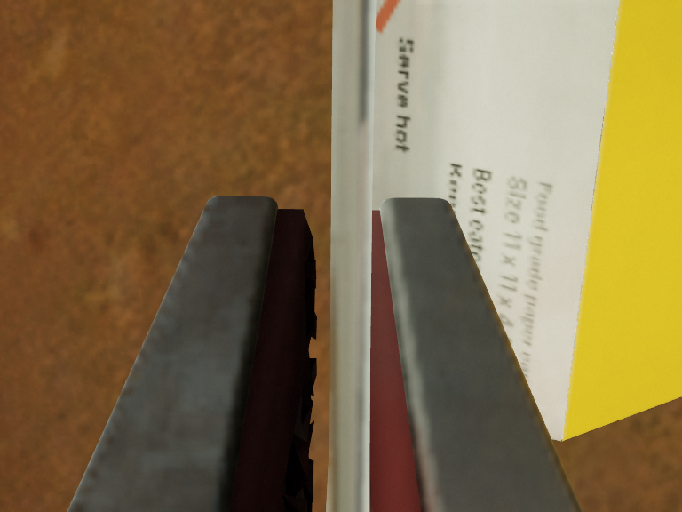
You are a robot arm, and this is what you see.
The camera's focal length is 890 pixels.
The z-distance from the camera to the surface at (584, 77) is 0.117 m.
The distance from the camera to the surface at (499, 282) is 0.136 m.
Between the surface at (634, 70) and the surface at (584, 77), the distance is 0.006 m.
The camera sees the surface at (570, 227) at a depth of 0.125 m.
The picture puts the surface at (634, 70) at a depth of 0.117 m.
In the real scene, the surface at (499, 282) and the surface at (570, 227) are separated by 0.016 m, point to point.
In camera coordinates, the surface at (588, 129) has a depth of 0.119 m.
